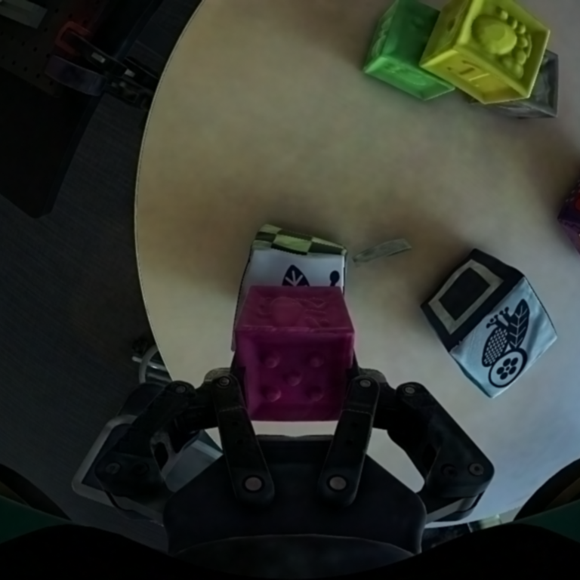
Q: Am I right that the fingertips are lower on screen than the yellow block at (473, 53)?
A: yes
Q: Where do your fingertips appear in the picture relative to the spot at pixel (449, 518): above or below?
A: above
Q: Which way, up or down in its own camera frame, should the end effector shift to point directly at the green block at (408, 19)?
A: up
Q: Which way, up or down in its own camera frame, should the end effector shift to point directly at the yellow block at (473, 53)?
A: up
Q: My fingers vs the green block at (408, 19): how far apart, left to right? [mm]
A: right: 75 millimeters
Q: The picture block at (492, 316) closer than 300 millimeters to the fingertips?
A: yes
